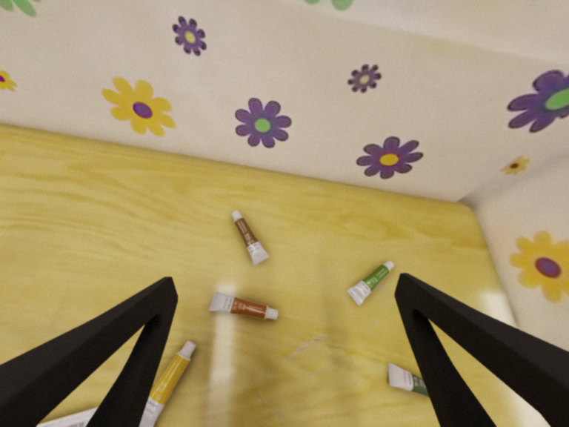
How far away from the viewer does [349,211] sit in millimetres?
311

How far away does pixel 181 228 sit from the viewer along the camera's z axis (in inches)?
10.34

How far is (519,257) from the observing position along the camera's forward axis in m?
0.278

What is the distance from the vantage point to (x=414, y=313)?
9.5 cm

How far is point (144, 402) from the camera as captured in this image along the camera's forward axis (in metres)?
0.084

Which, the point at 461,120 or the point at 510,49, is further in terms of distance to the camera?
the point at 461,120

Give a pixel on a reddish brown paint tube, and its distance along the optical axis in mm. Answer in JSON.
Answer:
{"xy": [236, 308], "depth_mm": 224}

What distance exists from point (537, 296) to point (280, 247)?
282mm

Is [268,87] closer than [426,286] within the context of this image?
No

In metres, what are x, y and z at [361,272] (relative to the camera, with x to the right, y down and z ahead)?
(0.088, 0.068, 0.274)

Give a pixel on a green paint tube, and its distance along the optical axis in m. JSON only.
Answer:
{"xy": [360, 296], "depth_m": 0.255}

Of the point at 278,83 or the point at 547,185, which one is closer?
the point at 278,83

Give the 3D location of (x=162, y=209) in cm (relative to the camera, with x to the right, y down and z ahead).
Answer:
(-13.7, -0.5, 26.9)

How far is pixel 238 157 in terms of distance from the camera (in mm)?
307

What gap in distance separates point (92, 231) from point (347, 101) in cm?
28.7

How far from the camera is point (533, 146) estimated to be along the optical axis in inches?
9.80

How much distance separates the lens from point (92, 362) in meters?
0.062

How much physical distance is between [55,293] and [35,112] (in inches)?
8.25

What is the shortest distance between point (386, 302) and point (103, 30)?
0.369 metres
